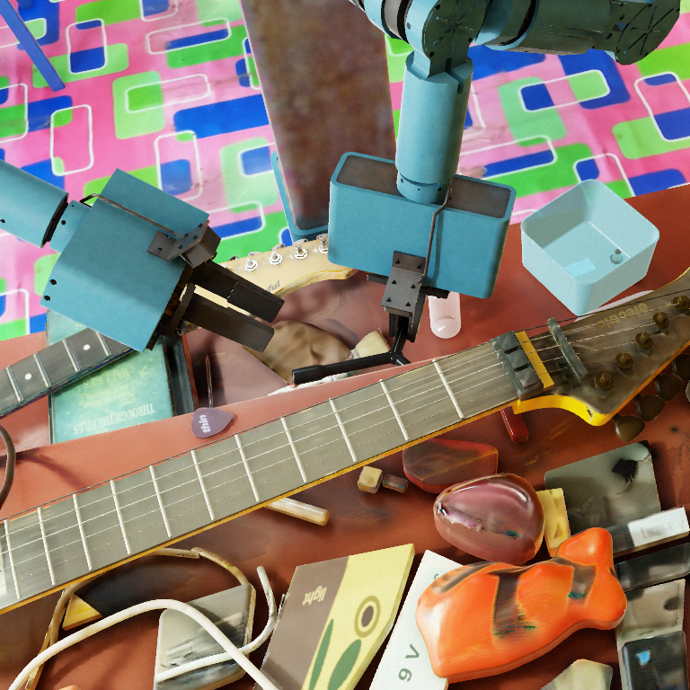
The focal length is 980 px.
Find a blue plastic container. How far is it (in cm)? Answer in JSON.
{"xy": [595, 212], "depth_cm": 103.5}
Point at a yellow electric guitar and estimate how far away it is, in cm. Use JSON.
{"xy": [557, 367], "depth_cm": 58.8}
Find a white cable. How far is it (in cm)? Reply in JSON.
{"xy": [273, 608], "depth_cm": 57.2}
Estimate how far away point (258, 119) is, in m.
2.380
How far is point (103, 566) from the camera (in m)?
0.548
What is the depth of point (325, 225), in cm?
110.3
